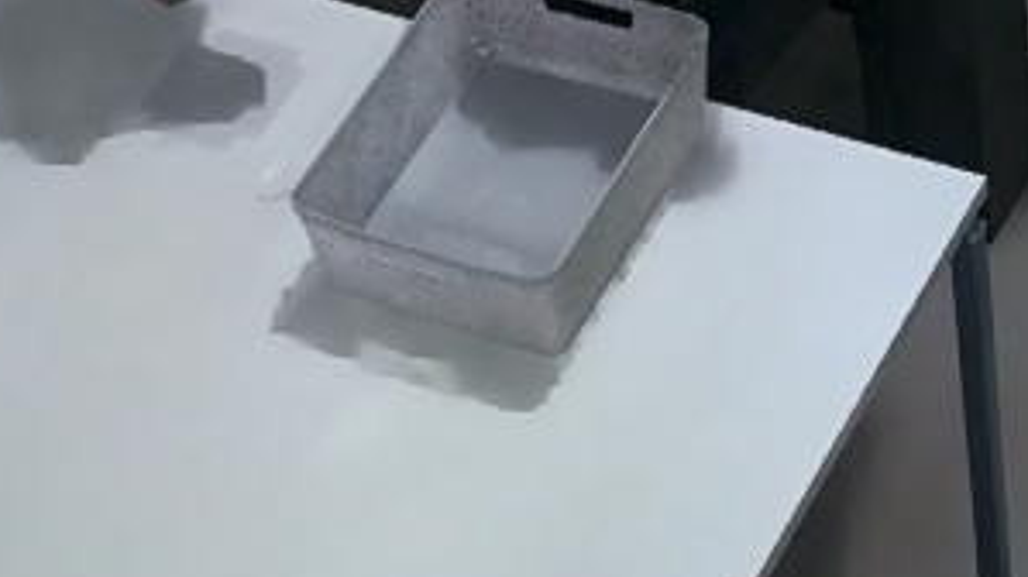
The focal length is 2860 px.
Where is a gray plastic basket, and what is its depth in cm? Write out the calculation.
Location: (524, 207)
Endpoints: (381, 69), (642, 231)
Apparent size = √((642 - 381)² + (231 - 69)²) = 307 px
Real size ≈ 29.8 cm
Depth = focal length × real size / apparent size = 2860 × 29.8 / 307 = 277.6 cm
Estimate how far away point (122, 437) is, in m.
2.644
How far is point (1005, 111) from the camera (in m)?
3.462
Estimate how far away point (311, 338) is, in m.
2.678
